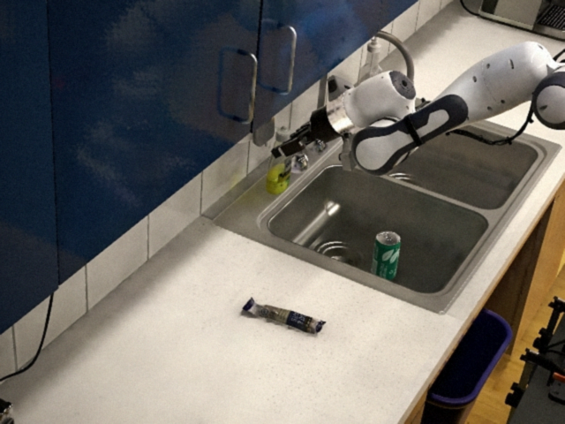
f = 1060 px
- What distance separates the countertop appliance located at (527, 18) from the camera? Tell me briefly.
- The countertop appliance located at (527, 18) sits 3.30m from the camera.
- Depth difference? the dish soap bottle located at (278, 184) vs. the wrapped snack bar located at (313, 324). Answer in a sentence.
- The extra depth of the dish soap bottle located at (278, 184) over the wrapped snack bar located at (313, 324) is 0.32m.
- How far away from the viewer does the soda can located at (387, 268) sit? Answer in a sentence.
- From the lens, the soda can located at (387, 268) is about 2.39m away.
- Which is closer to the camera if you compare the cupboard door located at (131, 88) and the faucet spout located at (408, 64)? Answer in a sentence.
- Between the cupboard door located at (131, 88) and the faucet spout located at (408, 64), the lens is nearest to the cupboard door.
- Determine the distance from the countertop appliance located at (527, 18) to the faucet spout located at (408, 64). Answer in a sentence.
- The straight-line distance between the countertop appliance located at (527, 18) and the faucet spout located at (408, 64) is 0.99m.
